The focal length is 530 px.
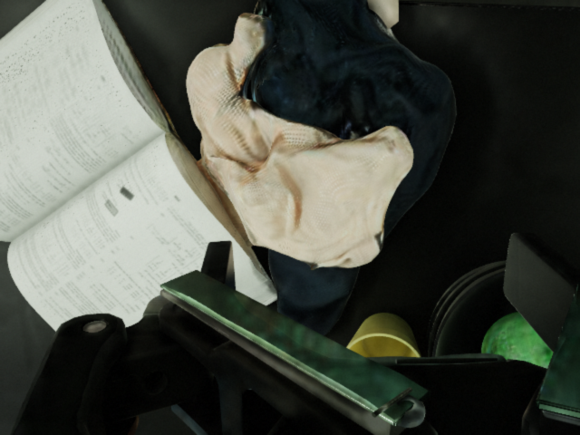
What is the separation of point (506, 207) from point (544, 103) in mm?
100

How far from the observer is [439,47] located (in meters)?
0.487

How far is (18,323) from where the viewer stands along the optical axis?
650 mm

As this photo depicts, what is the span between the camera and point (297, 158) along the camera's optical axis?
44.7cm

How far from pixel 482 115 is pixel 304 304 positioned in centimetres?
25.0

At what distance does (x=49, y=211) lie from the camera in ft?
1.890

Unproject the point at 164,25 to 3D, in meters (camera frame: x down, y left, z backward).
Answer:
(-0.197, 0.129, -0.540)

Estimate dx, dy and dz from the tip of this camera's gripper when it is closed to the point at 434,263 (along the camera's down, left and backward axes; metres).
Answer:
(0.036, -0.119, -0.348)

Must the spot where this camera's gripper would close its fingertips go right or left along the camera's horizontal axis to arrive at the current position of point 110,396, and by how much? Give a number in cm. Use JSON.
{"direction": "left", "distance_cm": 6.3}

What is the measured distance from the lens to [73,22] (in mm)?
535

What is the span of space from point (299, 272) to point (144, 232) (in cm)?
15.9

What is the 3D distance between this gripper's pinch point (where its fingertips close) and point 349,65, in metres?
0.302

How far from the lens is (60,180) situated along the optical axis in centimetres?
54.5

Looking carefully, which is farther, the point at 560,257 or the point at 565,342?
the point at 560,257

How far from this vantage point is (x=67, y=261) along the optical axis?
0.550m

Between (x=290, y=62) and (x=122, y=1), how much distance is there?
8.56 inches

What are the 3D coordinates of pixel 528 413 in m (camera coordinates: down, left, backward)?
(0.029, -0.036, -0.079)

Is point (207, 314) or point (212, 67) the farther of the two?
point (212, 67)

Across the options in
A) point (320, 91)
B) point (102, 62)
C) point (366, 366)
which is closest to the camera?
point (366, 366)

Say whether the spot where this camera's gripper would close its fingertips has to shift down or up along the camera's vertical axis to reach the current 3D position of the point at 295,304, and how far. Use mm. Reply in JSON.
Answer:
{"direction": "down", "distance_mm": 79}

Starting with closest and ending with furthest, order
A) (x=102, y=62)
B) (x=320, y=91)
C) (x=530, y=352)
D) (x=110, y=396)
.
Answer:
(x=110, y=396) → (x=530, y=352) → (x=320, y=91) → (x=102, y=62)

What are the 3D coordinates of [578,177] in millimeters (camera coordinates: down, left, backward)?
(-37, -264, -481)

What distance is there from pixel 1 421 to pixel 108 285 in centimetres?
30.1

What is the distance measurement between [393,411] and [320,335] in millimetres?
22

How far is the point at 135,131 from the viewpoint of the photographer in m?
0.522

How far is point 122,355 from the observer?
110mm

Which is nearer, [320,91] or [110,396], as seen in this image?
[110,396]
